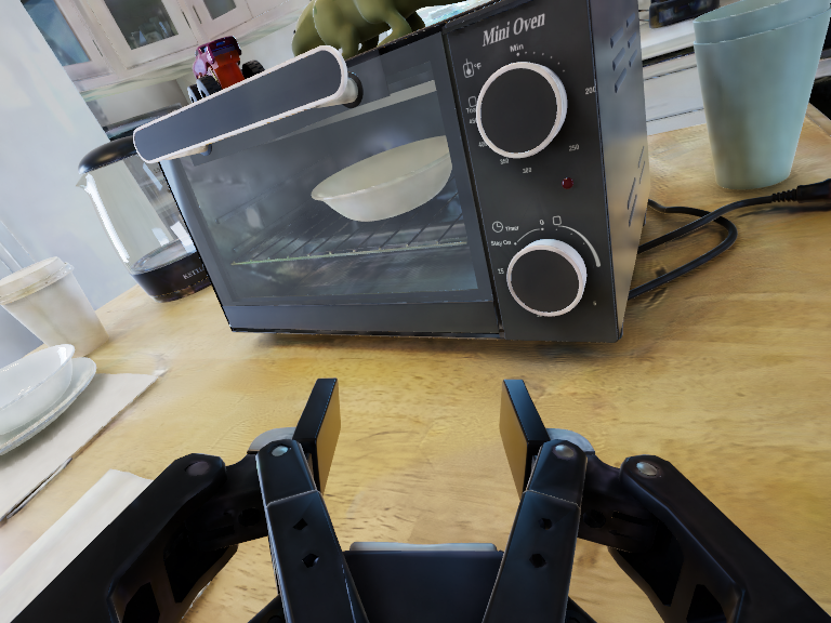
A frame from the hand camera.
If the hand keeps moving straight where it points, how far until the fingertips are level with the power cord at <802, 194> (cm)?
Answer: Roughly 21.4 centimeters.
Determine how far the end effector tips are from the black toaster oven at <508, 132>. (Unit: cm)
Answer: Roughly 13.8 centimeters.
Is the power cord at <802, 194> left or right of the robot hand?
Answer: Right.
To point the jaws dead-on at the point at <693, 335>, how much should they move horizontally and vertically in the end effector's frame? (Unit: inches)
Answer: 6.7 inches right, then 1.0 inches down.
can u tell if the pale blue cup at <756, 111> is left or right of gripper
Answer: Right.
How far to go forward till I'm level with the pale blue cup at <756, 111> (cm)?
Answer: Roughly 25.6 centimeters.
